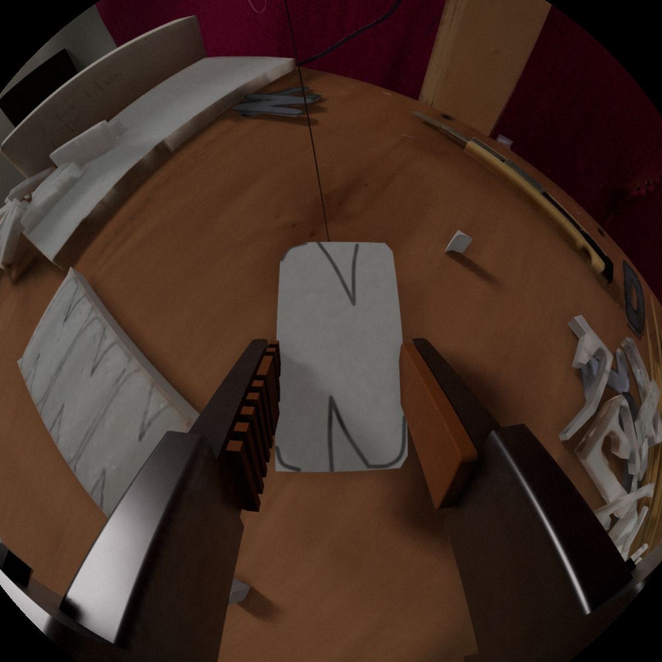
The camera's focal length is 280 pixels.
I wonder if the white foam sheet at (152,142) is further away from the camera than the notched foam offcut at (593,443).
Yes.
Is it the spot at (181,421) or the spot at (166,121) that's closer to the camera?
The spot at (181,421).
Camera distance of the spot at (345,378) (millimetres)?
68 millimetres.
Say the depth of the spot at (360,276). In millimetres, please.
77 millimetres.
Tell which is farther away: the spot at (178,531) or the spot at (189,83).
The spot at (189,83).
